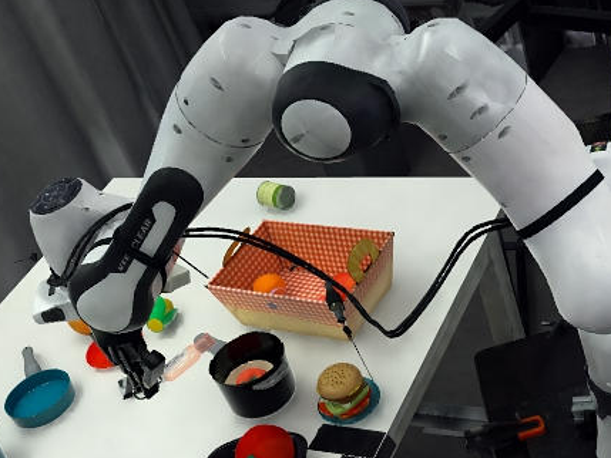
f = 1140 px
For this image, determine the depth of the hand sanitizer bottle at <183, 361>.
Roughly 162 cm
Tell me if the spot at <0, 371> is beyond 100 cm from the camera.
Yep
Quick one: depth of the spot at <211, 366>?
Roughly 171 cm
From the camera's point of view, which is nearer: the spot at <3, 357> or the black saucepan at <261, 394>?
The black saucepan at <261, 394>
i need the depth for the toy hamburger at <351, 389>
Roughly 161 cm
